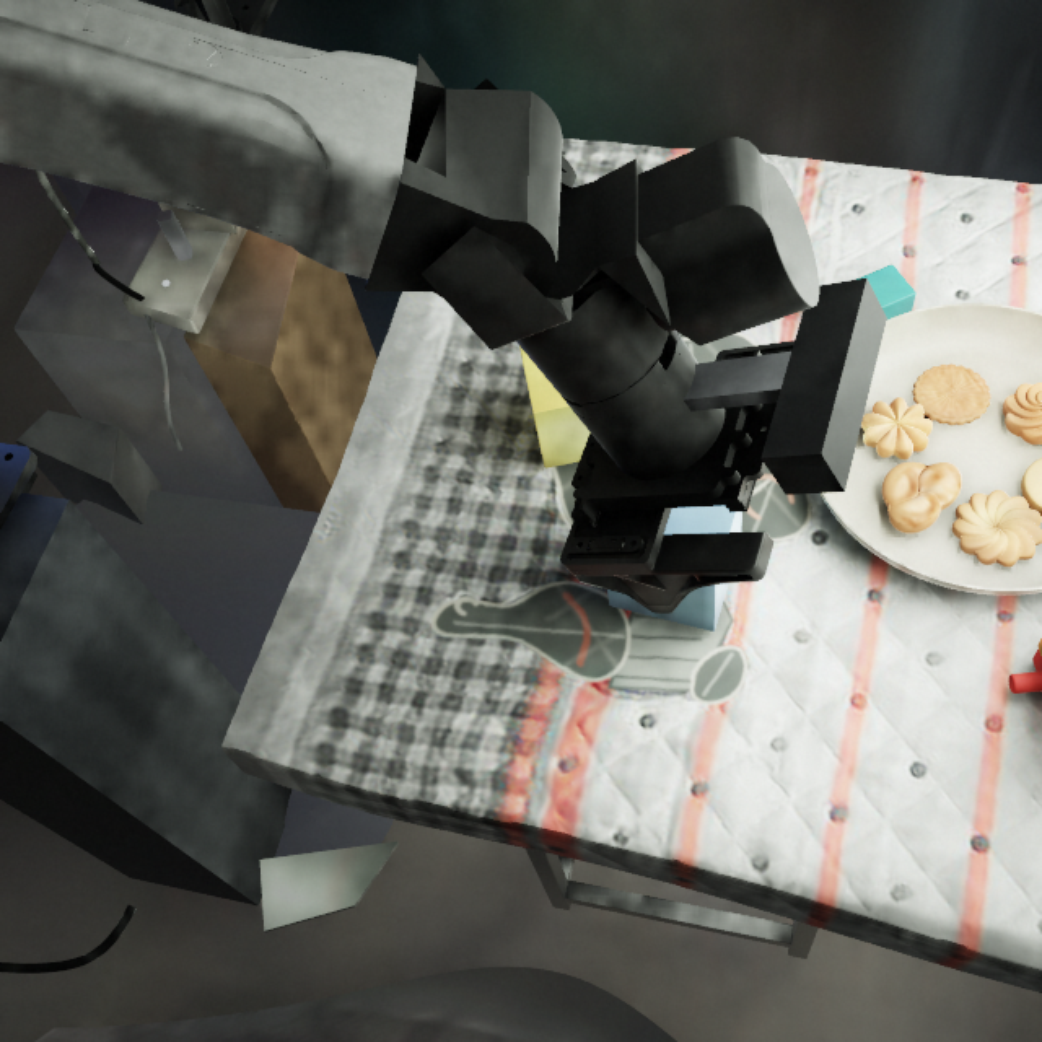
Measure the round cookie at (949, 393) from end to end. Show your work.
True span ≈ 4.4 cm
Opposite edges: (913, 387), (989, 400)
Apparent span = √((989 − 913)² + (400 − 387)²) = 77 px
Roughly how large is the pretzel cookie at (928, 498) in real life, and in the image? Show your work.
True span ≈ 3.9 cm
Opposite edges: (882, 498), (955, 498)
Apparent span = 955 − 882 = 73 px
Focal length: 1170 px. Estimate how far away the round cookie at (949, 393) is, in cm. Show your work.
Depth = focal length × true span / apparent span = 1170 × 4.4 / 77 = 66.9 cm
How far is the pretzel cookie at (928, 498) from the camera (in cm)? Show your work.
Depth = focal length × true span / apparent span = 1170 × 3.9 / 73 = 62.5 cm
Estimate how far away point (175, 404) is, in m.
1.292
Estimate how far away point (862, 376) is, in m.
0.473
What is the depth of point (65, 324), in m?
1.225
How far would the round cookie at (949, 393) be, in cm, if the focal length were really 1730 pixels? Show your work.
Depth = focal length × true span / apparent span = 1730 × 4.4 / 77 = 98.9 cm
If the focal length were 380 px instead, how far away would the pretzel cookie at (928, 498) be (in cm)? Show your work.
Depth = focal length × true span / apparent span = 380 × 3.9 / 73 = 20.3 cm
